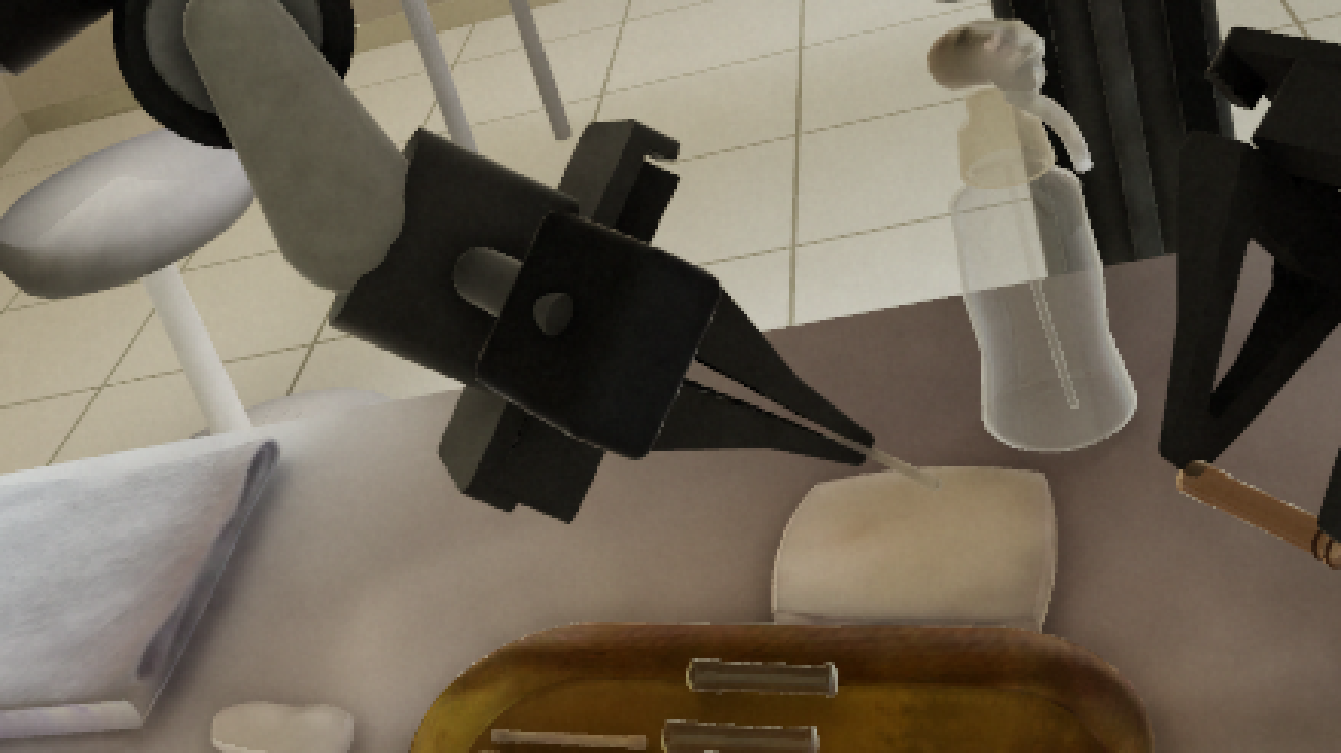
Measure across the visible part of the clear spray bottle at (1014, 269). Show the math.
Physical size ≈ 4.3 cm
Opposite edges: (960, 279), (1099, 254)
Size in the image = sqrt((1099 - 960)^2 + (279 - 254)^2) = 141 px
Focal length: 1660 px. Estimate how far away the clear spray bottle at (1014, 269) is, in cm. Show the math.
Depth = focal length * physical size / size in the image = 1660 * 4.3 / 141 = 50.6 cm
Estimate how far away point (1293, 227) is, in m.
0.41
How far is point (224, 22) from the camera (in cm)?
38.0
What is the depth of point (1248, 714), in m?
0.43
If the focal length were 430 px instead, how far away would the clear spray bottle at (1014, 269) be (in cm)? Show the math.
Depth = focal length * physical size / size in the image = 430 * 4.3 / 141 = 13.1 cm
